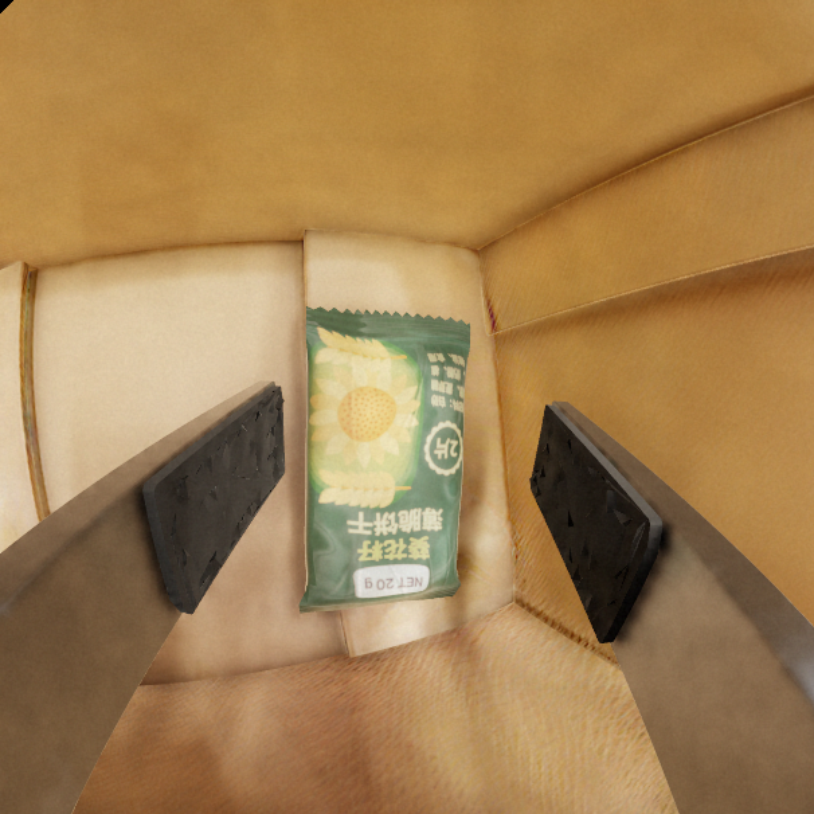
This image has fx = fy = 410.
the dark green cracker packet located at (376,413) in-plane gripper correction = left by 10 mm and up by 1 mm
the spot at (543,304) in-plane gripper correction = right by 39 mm and up by 30 mm
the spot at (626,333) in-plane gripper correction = right by 55 mm and up by 25 mm
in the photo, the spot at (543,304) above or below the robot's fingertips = above
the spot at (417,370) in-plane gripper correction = right by 1 mm and up by 11 mm
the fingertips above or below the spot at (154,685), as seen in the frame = above
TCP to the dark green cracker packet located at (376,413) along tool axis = 17 mm
